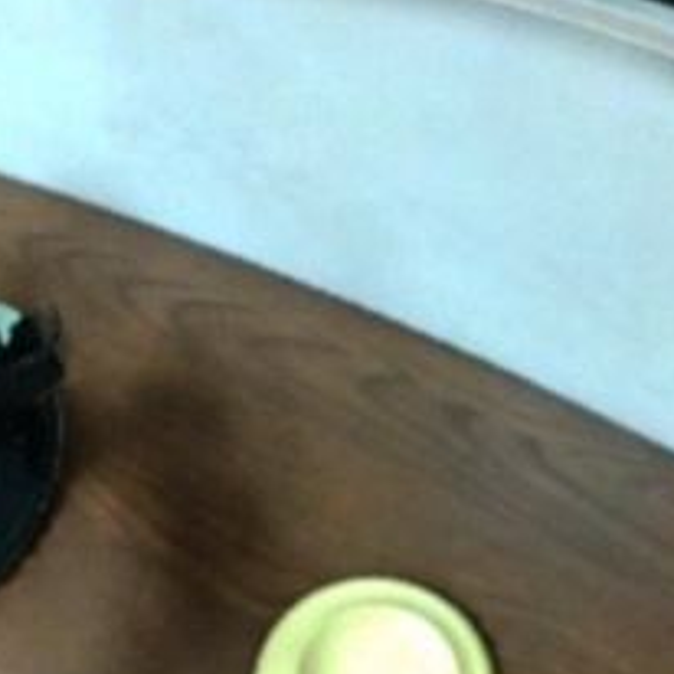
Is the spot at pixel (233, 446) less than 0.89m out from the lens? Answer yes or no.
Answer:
Yes
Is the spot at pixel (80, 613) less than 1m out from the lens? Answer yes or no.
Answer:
Yes
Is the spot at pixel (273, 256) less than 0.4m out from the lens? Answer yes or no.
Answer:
No
